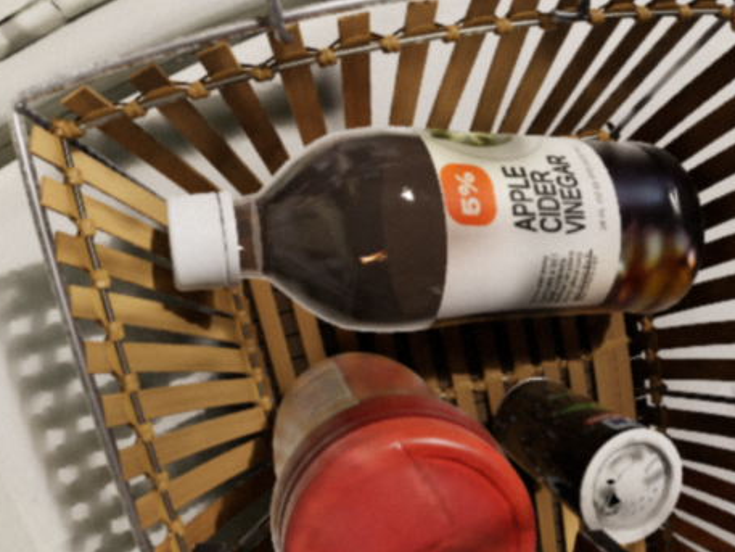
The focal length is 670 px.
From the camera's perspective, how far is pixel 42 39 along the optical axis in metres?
0.257

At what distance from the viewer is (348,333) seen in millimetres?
276

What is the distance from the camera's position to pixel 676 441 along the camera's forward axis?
0.936 feet

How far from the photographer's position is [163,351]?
0.213 meters

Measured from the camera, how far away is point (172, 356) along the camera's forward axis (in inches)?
8.57

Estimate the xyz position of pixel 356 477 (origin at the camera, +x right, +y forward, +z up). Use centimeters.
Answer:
(-0.2, 14.8, -4.5)

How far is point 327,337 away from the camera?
0.278 metres

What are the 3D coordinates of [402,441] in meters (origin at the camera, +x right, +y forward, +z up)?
(0.008, 0.150, -0.037)

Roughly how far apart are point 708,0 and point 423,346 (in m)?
0.179

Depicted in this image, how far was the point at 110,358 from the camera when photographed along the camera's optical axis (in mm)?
185

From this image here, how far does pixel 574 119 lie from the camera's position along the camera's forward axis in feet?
0.870
